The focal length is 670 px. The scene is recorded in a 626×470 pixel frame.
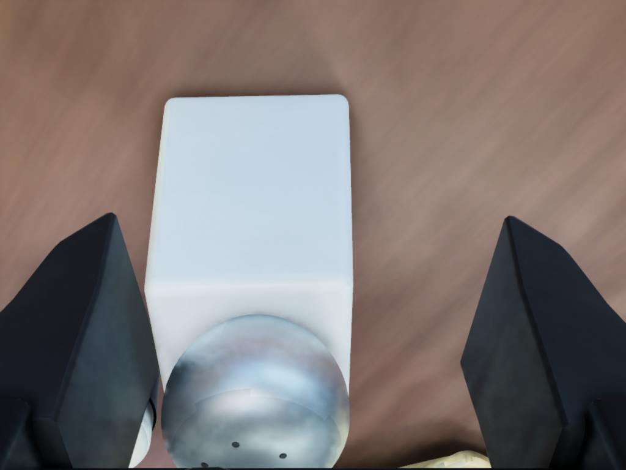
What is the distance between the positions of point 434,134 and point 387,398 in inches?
3.25

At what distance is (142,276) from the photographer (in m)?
0.161

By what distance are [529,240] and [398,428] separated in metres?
0.117

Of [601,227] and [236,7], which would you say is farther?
[601,227]

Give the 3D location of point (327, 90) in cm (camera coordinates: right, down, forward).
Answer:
(0.3, -2.9, 13.5)

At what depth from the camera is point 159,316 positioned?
3.71 inches

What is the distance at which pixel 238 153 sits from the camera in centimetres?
11.7

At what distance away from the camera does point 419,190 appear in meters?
0.150

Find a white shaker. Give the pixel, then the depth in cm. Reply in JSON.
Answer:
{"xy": [231, 334], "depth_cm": 8.7}

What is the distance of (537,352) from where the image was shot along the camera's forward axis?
0.078 metres

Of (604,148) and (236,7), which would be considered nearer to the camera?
(236,7)

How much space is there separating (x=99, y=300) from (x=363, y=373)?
110 millimetres

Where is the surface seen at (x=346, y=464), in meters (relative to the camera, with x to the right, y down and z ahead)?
(0.010, 0.070, 0.207)

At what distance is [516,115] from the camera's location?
0.140 m

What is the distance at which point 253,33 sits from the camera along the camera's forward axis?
0.128 metres

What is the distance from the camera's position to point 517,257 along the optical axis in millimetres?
91

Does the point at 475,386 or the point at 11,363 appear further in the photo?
the point at 475,386

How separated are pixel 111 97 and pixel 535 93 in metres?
0.086
